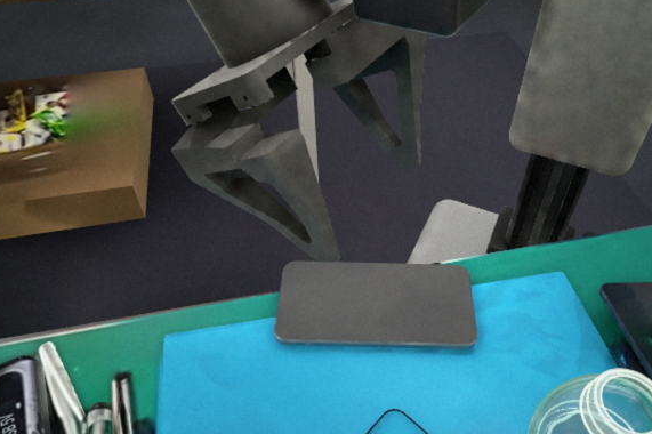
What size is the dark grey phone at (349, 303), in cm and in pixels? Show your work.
Physical size ≈ 15.0 cm
Endpoints: (277, 302), (473, 307)
Size in pixels = sqrt((473 - 277)^2 + (307 - 302)^2) = 196 px
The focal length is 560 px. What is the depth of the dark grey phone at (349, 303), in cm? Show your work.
Distance from the camera = focal length * physical size / size in pixels = 560 * 15.0 / 196 = 42.9 cm
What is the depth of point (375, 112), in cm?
32.6
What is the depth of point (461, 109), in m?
1.931
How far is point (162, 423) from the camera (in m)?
0.368
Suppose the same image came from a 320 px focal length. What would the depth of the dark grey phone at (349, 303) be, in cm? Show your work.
Distance from the camera = focal length * physical size / size in pixels = 320 * 15.0 / 196 = 24.5 cm
